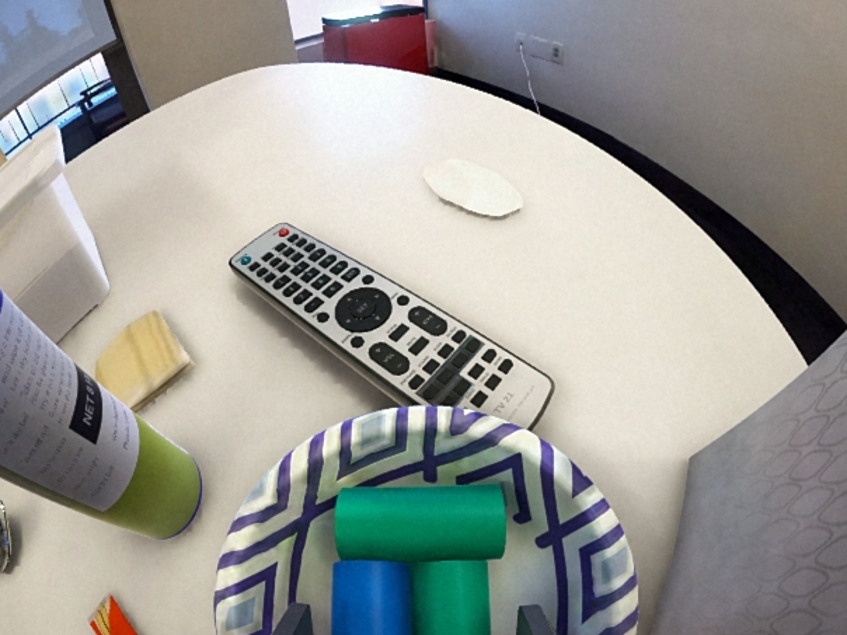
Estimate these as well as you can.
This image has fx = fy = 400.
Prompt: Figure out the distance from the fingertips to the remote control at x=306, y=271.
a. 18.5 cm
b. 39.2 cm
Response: a. 18.5 cm

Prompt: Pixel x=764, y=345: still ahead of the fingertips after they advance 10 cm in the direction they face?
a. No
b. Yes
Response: a. No

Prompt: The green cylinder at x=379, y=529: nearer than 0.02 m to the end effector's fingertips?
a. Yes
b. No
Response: b. No

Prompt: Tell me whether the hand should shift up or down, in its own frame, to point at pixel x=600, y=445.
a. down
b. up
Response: b. up

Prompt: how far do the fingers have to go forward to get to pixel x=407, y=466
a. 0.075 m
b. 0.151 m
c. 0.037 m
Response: c. 0.037 m

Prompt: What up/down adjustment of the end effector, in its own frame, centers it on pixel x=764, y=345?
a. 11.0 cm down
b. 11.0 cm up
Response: b. 11.0 cm up

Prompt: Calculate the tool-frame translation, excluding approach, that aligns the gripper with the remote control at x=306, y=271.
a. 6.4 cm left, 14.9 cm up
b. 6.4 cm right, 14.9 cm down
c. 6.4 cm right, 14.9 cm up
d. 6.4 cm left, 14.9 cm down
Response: a. 6.4 cm left, 14.9 cm up

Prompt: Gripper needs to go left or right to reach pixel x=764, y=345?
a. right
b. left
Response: a. right

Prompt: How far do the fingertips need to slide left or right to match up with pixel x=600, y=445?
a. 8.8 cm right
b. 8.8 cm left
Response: a. 8.8 cm right

